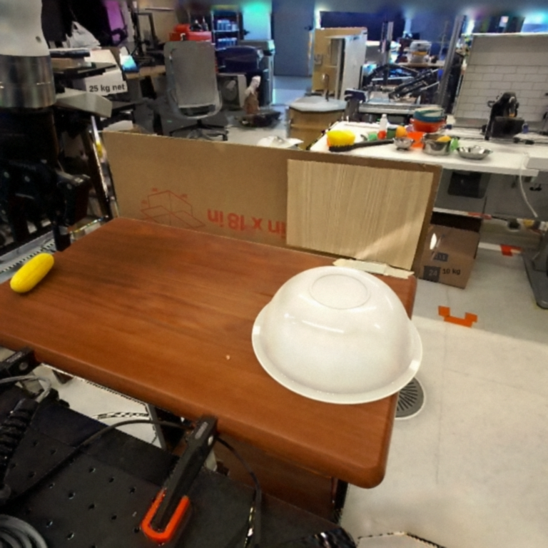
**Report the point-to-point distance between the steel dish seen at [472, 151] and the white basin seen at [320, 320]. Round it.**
58 in

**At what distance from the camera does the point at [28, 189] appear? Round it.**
17 in

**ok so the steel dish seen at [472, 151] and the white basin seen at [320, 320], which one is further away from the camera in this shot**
the steel dish

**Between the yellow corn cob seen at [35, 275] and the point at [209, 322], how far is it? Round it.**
11 in

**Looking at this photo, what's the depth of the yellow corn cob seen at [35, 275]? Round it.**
22 in

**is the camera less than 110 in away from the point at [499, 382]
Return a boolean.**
true

